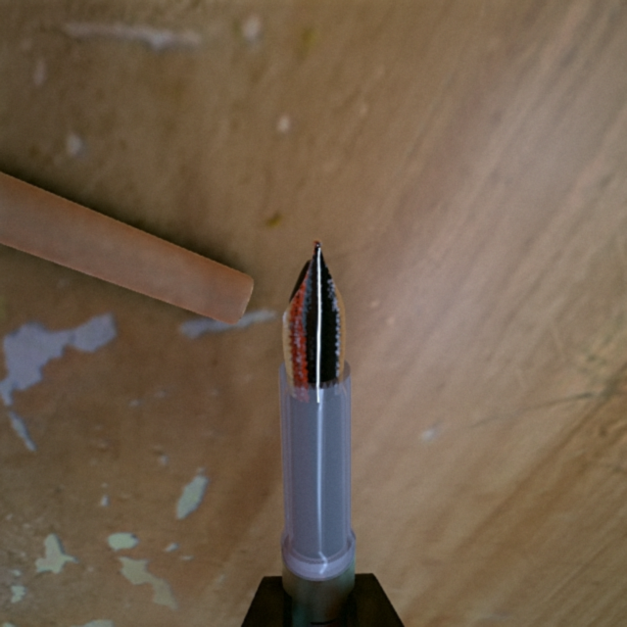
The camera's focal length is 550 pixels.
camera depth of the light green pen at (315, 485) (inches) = 3
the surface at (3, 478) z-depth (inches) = 5
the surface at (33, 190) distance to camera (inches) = 3
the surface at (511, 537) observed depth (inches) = 5
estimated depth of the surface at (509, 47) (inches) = 3
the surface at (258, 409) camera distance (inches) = 5
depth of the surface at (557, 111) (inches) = 4
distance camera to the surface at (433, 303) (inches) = 4
